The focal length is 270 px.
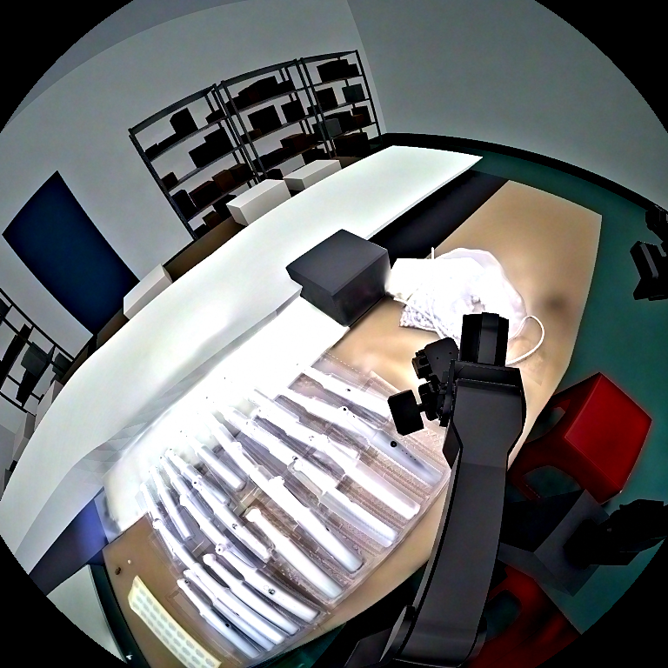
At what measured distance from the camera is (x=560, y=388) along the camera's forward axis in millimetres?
977

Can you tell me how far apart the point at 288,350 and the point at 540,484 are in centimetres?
116.6

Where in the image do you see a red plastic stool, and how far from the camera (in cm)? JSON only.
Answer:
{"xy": [596, 410], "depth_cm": 50.7}

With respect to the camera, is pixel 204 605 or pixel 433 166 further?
pixel 433 166

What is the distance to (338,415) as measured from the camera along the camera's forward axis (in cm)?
40.9

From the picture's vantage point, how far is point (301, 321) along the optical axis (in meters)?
0.64

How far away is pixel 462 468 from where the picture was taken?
0.504 ft

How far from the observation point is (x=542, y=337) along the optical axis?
0.44 metres

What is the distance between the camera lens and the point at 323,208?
852 mm

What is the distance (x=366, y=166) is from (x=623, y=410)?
53.82 inches

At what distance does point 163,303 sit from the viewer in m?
0.81

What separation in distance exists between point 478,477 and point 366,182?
1.02 metres

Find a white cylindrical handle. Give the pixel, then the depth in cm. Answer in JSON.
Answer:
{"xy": [321, 529], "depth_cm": 31.9}

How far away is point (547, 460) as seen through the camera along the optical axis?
0.59 meters

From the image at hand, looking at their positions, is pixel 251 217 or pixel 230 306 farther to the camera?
pixel 251 217

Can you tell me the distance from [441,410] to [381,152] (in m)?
1.35

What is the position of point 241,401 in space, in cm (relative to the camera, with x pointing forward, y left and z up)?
(55.0, 20.2, -14.7)

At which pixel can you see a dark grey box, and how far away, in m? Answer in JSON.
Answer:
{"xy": [358, 278], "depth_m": 0.541}

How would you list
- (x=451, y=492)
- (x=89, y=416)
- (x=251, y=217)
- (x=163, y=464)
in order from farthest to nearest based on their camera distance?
(x=251, y=217), (x=89, y=416), (x=163, y=464), (x=451, y=492)

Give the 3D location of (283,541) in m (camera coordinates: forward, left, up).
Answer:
(0.310, 0.075, -0.307)
